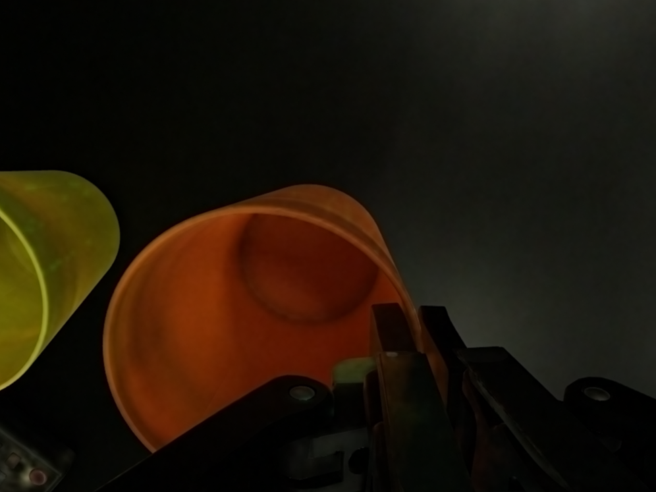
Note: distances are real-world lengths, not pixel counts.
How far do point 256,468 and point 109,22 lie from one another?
0.21 m

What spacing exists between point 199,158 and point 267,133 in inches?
1.25

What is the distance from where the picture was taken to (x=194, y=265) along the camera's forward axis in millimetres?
202

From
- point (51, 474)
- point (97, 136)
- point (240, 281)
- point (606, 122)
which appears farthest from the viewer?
point (51, 474)

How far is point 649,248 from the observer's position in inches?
10.73

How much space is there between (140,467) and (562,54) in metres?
0.23

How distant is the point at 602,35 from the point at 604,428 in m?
0.18

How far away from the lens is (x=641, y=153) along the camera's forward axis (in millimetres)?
263

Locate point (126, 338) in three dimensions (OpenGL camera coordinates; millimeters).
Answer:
(-52, -24, -170)

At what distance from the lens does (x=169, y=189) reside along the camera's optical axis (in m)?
0.29

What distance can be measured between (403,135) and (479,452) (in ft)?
0.56

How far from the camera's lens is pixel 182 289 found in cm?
19.8

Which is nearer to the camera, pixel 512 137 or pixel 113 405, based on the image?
pixel 512 137

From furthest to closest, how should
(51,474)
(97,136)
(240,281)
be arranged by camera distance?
1. (51,474)
2. (97,136)
3. (240,281)

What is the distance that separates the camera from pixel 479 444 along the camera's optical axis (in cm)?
12.2

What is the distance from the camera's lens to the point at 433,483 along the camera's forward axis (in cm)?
8.3

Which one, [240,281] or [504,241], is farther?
[504,241]

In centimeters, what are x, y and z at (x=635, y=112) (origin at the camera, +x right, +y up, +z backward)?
(12.1, 5.3, -25.9)

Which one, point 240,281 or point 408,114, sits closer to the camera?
point 240,281

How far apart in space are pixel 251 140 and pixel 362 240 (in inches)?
5.44

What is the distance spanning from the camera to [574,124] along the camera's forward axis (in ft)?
0.86

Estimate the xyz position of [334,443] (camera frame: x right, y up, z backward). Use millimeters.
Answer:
(1, -37, -122)

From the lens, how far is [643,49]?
25.3 cm
